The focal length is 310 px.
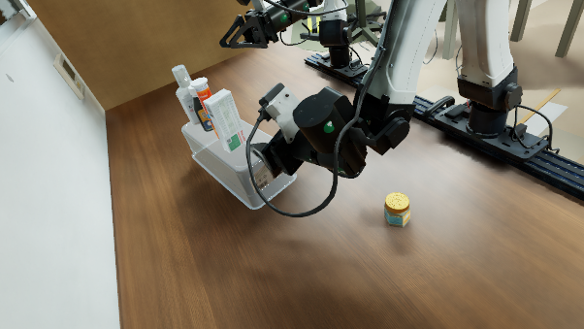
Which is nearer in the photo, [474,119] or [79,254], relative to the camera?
[79,254]

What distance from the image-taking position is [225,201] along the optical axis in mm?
686

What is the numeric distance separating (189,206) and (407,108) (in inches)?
20.16

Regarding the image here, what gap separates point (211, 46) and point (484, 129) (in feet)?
3.610

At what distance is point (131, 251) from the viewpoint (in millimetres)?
636

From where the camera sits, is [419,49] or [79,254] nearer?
[419,49]

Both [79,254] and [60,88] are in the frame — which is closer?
[79,254]

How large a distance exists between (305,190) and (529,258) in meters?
0.389

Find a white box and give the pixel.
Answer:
(218,114)

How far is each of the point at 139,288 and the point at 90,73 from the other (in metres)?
0.946

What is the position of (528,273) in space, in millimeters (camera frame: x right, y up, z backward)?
(337, -155, -439)

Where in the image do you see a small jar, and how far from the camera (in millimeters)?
(404, 219), 524 millimeters

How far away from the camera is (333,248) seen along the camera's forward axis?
1.763ft

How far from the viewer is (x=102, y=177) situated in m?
0.809

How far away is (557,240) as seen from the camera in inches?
18.27

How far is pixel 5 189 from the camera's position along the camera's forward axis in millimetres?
418

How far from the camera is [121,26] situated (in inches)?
44.25

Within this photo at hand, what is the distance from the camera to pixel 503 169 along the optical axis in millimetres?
583

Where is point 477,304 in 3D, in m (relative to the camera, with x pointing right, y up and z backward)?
(0.256, -0.192, -0.424)
